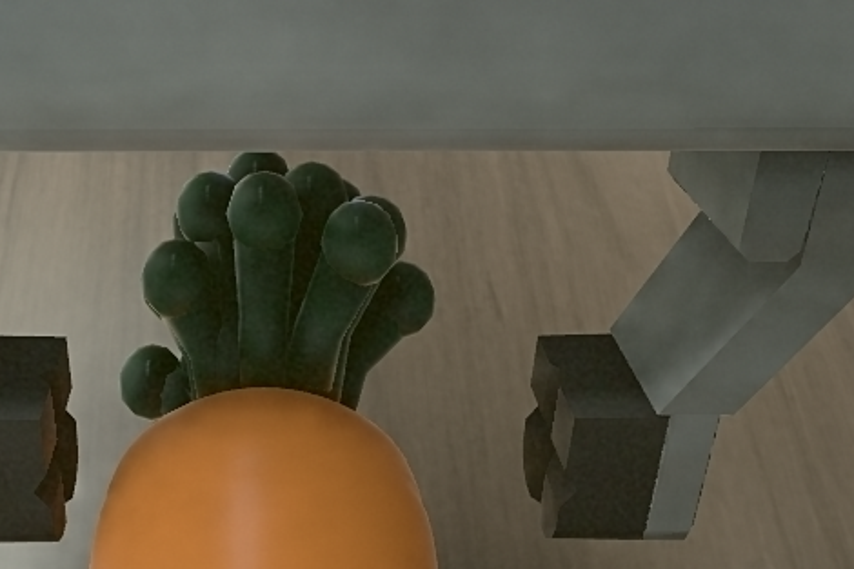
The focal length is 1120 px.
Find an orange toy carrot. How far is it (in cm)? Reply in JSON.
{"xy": [300, 544], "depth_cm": 10.4}
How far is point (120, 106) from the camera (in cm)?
8.5
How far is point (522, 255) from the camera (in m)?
0.335
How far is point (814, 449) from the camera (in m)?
0.297
